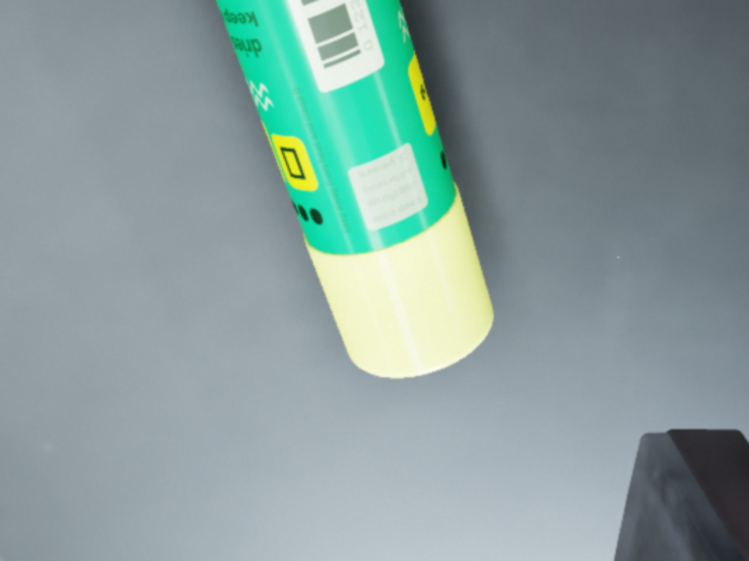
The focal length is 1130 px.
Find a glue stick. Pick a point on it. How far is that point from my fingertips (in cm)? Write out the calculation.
Where the fingertips would meet: pixel (254, 516), depth ≈ 8.7 cm
Glue stick: pixel (382, 147), depth ≈ 19.5 cm
Forward = object depth - fingertip depth = 19.5 - 8.7 = 10.8 cm
Right of the fingertips ≈ 2.4 cm
Down from the fingertips ≈ -4.3 cm
Distance = √(forward² + right² + down²) = √(10.8² + 2.4² + (-4.3)²) = 11.9 cm
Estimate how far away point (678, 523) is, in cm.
7.1
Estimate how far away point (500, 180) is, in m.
0.232
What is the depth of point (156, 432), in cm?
26.2
